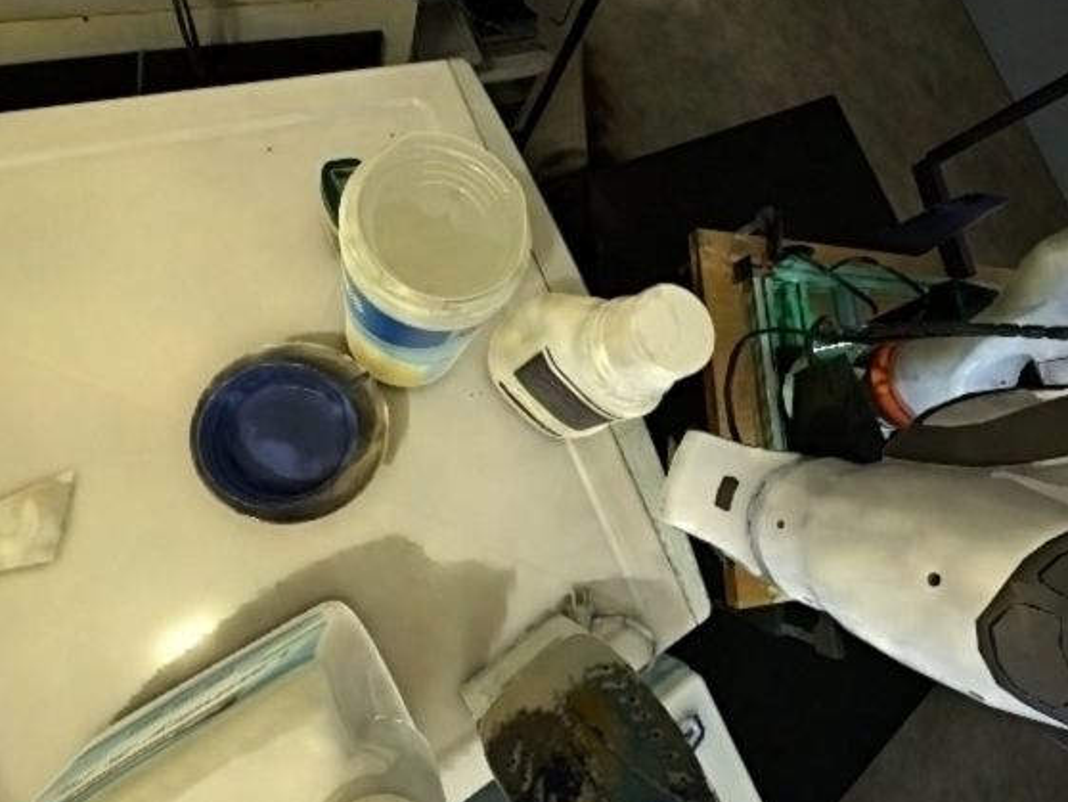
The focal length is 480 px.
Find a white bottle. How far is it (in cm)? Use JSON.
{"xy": [519, 347], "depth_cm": 39.4}
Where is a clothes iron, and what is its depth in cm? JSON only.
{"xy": [575, 762], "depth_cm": 30.1}
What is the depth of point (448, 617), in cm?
42.7
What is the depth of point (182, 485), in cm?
38.0
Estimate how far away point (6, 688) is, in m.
0.33
